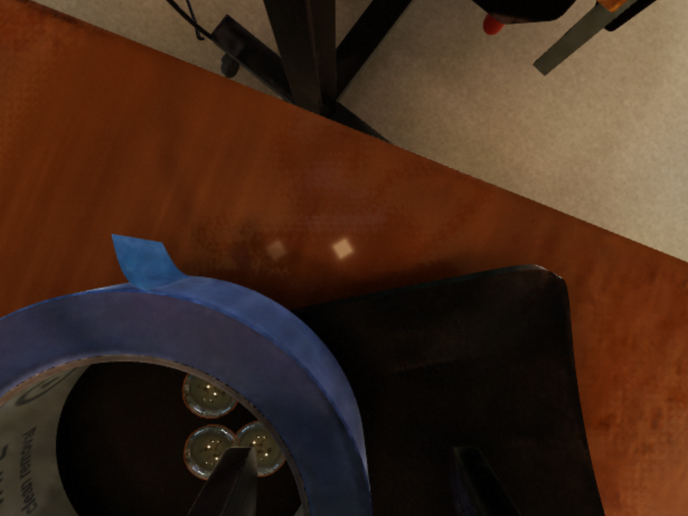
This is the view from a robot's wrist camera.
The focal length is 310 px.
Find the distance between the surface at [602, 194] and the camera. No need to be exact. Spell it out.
thirty-five inches
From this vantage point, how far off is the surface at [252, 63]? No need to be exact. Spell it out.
thirty inches
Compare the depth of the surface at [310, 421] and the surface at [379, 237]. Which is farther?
the surface at [379, 237]
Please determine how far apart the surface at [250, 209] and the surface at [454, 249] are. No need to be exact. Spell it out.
three inches
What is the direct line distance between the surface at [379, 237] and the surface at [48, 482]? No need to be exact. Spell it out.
five inches
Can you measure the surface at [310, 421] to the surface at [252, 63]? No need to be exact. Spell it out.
thirty-five inches
